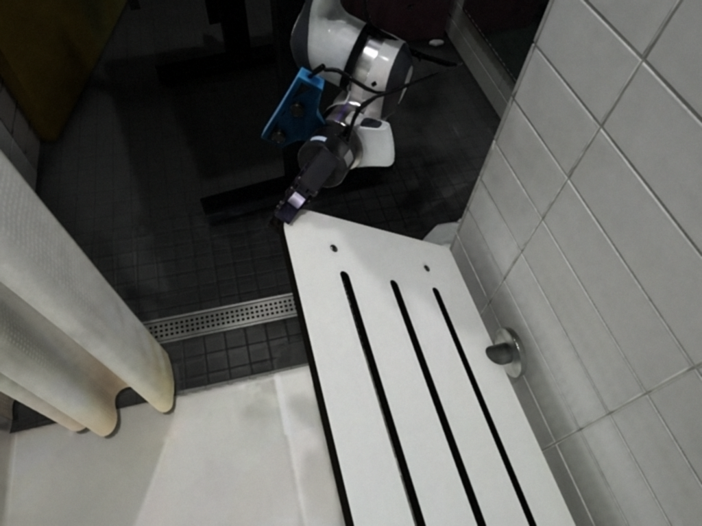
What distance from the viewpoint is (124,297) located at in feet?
4.06

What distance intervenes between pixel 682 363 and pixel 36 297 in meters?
0.70

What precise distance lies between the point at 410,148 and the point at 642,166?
123.2 cm

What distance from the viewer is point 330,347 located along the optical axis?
519 mm

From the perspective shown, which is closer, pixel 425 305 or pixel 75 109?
pixel 425 305

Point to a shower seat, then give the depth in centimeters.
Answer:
(410, 326), 63.4 centimeters

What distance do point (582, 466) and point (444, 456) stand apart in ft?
0.72

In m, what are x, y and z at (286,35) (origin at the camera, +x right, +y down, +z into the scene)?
(-0.136, -0.483, 1.007)

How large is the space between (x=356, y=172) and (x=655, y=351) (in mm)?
1098

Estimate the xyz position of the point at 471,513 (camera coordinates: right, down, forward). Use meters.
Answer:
(0.129, 0.266, 0.505)

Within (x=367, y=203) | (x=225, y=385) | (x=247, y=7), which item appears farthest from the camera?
(x=247, y=7)

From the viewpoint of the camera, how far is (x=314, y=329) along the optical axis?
0.52 meters

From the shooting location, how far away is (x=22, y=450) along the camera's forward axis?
1.02 m

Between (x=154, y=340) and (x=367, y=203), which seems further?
(x=367, y=203)

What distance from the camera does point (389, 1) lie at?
5.879ft

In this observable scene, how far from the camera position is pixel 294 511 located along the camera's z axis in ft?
3.27

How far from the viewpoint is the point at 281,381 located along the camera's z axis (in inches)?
44.87

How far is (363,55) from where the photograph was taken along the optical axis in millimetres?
660
